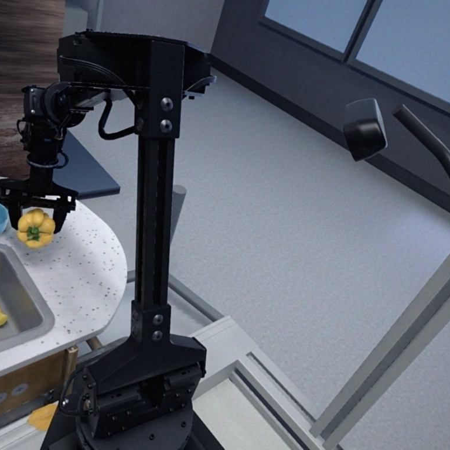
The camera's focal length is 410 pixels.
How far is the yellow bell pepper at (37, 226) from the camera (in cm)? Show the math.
Physical size ≈ 5.6 cm
Edges: (22, 242), (49, 215)
Apparent size = √((49 - 22)² + (242 - 215)²) = 38 px
Depth = focal length × physical size / apparent size = 410 × 5.6 / 38 = 60.4 cm
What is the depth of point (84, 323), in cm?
55.7
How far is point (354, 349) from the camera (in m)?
1.470
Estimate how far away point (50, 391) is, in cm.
57.9
